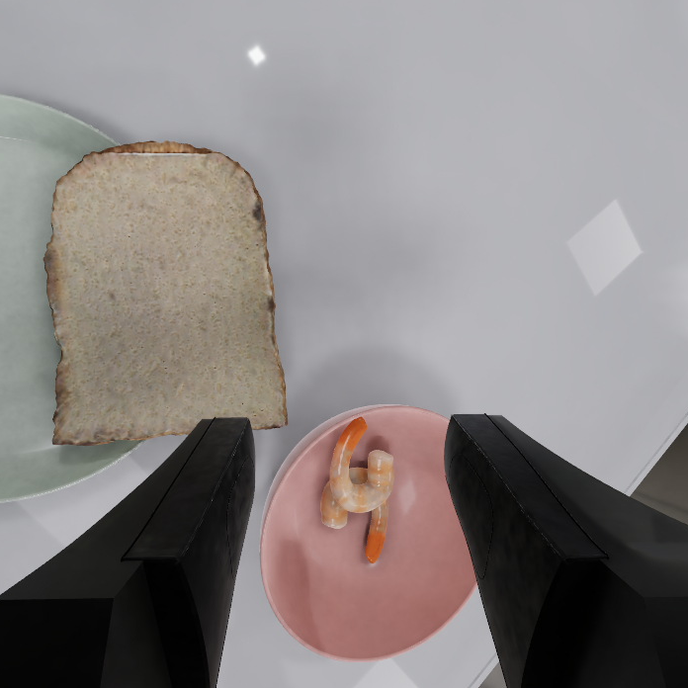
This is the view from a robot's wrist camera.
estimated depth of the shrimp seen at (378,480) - 25 centimeters
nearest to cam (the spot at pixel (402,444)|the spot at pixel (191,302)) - The spot at pixel (191,302)
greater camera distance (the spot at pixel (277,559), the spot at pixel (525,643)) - The spot at pixel (277,559)
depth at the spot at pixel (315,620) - 23 centimeters
